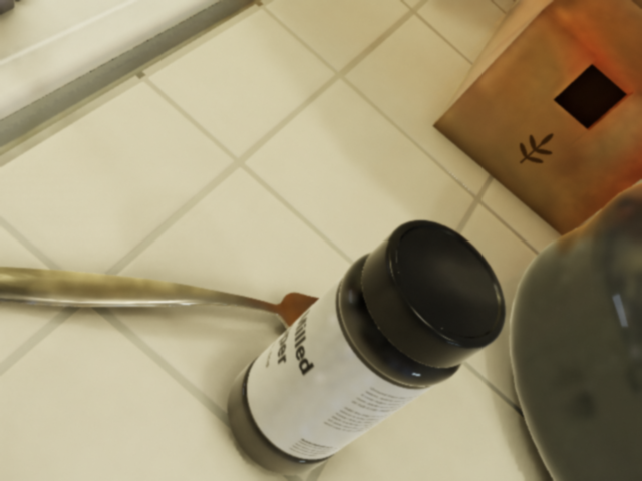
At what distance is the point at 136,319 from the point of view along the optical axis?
282 mm

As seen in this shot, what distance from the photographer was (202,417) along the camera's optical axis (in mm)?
274

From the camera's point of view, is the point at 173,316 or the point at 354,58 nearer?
the point at 173,316

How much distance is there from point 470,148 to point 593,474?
20.8 centimetres

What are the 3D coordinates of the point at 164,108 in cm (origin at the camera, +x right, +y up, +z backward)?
(-7.1, 6.0, -35.0)

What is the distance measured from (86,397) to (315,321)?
0.08m

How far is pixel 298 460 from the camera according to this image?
26.6cm

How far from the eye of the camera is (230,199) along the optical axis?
340 mm

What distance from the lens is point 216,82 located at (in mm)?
378

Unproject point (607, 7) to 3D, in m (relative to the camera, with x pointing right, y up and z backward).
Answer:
(0.132, 0.108, -0.355)

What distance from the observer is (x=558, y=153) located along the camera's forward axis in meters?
0.43

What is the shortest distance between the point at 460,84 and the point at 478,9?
11.8 cm

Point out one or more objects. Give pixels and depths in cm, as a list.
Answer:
- utensil [44,280]: 26.5 cm

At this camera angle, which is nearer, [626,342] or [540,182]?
[626,342]

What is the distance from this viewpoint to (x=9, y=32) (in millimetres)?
333

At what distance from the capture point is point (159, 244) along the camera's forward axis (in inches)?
12.07

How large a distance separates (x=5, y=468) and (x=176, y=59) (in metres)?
0.21
